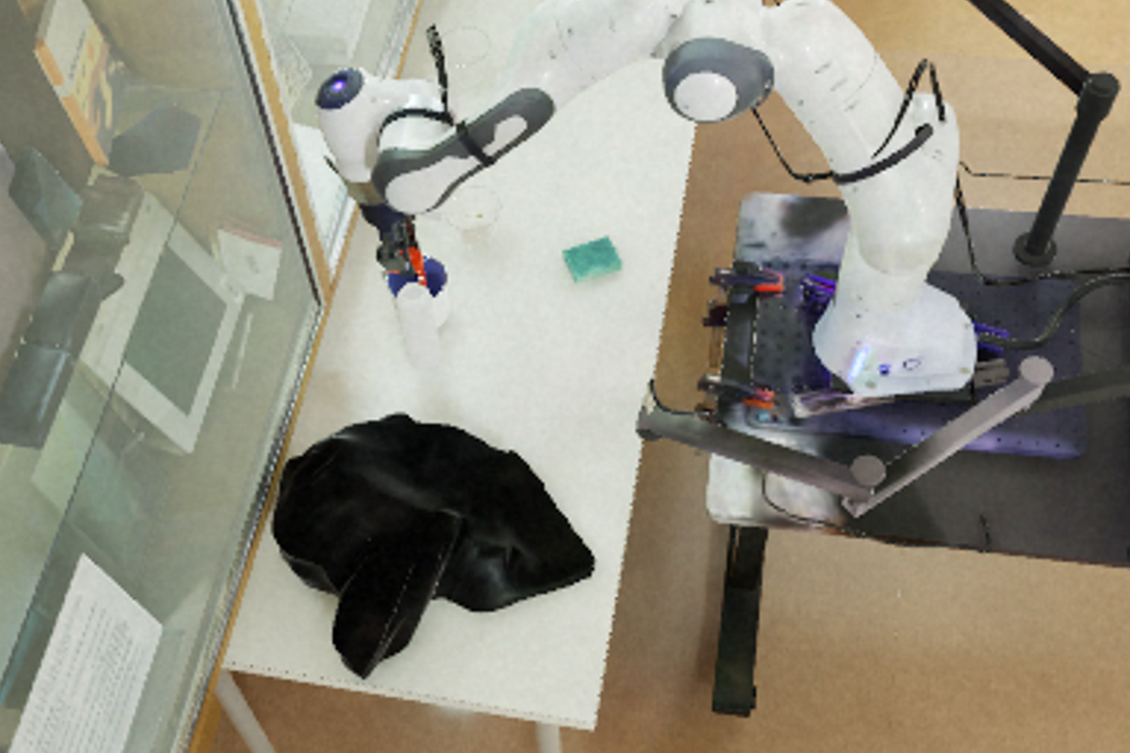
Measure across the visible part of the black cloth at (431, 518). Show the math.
Actual size ≈ 38.5 cm
Edges: (300, 577), (535, 472)
Size in pixels = √((535 - 300)² + (577 - 472)²) = 257 px
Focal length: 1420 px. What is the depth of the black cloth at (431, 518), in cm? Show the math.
Distance = focal length · actual size / size in pixels = 1420 · 38.5 / 257 = 212.7 cm
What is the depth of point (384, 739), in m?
2.774
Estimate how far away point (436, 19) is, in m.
2.633
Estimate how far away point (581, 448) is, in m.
2.148
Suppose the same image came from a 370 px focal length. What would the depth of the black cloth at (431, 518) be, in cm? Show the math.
Distance = focal length · actual size / size in pixels = 370 · 38.5 / 257 = 55.4 cm
